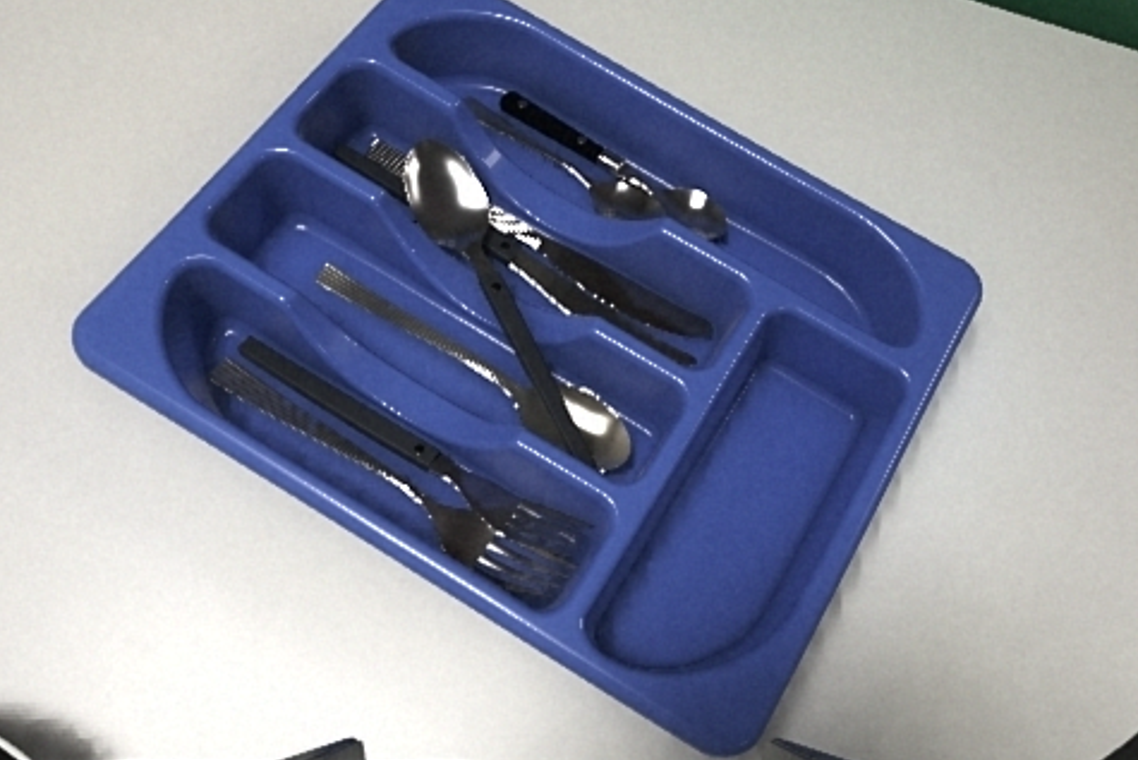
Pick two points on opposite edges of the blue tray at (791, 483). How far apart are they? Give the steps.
True size ~ 34.5 cm
Edges: (247, 140), (867, 528)
Size in the image = sqrt((867 - 247)**2 + (528 - 140)**2) = 731 px
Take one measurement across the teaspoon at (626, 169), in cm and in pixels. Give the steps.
True size ~ 14.6 cm
Edges: (503, 95), (725, 229)
Size in the image = sqrt((725 - 503)**2 + (229 - 95)**2) = 259 px
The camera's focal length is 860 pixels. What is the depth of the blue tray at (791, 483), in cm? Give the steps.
Depth = focal length * true size / size in the image = 860 * 34.5 / 731 = 40.6 cm
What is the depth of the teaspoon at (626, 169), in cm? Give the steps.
Depth = focal length * true size / size in the image = 860 * 14.6 / 259 = 48.5 cm
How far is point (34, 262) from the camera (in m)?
0.429
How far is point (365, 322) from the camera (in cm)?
43.8
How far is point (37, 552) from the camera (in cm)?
38.7
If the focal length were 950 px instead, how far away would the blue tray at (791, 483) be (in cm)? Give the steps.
Depth = focal length * true size / size in the image = 950 * 34.5 / 731 = 44.8 cm
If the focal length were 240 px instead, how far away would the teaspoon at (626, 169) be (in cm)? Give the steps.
Depth = focal length * true size / size in the image = 240 * 14.6 / 259 = 13.5 cm
